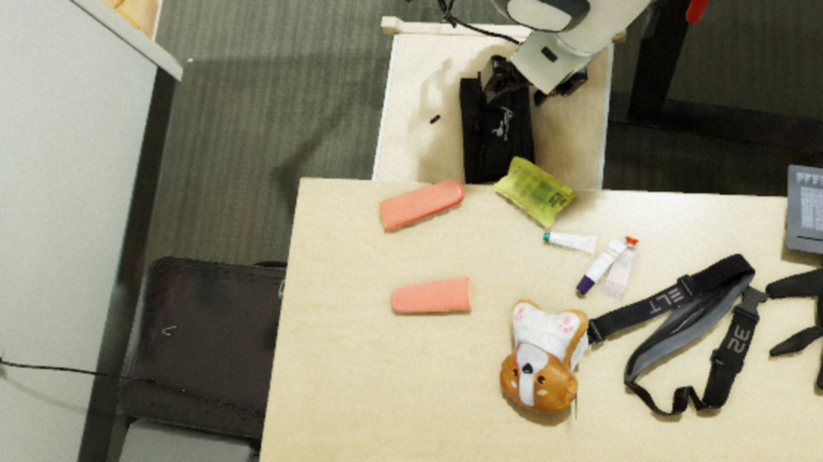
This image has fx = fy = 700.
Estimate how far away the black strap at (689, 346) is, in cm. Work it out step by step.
True span ≈ 18.3 cm
Endpoints: (623, 377), (759, 315)
Apparent span = √((759 - 623)² + (377 - 315)²) = 149 px
Depth = focal length · true span / apparent span = 700 · 18.3 / 149 = 86.0 cm
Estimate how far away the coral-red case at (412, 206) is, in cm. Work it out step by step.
True span ≈ 11.9 cm
Endpoints: (382, 216), (464, 189)
Apparent span = √((464 - 382)² + (216 - 189)²) = 86 px
Depth = focal length · true span / apparent span = 700 · 11.9 / 86 = 96.9 cm
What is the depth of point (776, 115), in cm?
160.1
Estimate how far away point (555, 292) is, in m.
0.91
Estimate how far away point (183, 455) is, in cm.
158.3
